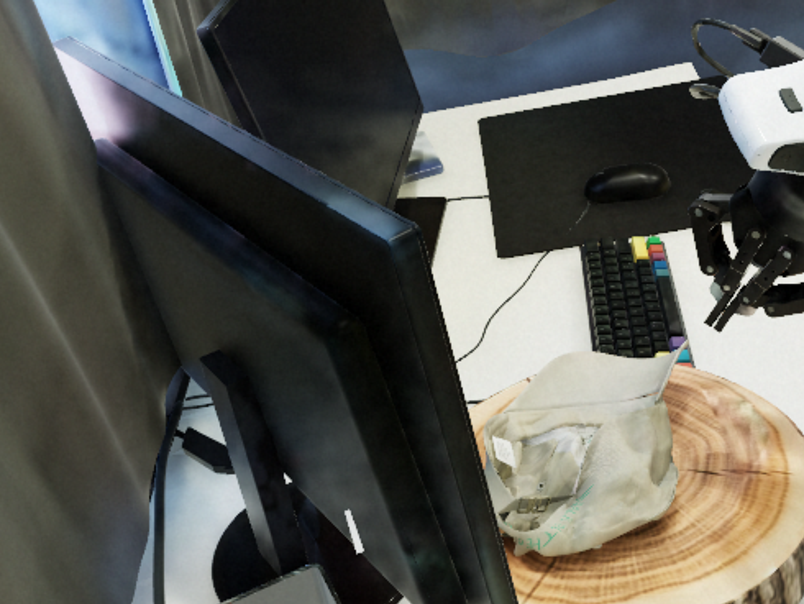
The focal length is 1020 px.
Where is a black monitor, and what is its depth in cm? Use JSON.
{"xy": [233, 253], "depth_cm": 67.5}
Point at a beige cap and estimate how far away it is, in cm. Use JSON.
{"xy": [589, 424], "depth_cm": 91.5}
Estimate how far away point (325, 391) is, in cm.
63.4
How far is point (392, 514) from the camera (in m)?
0.65
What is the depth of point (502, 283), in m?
1.27
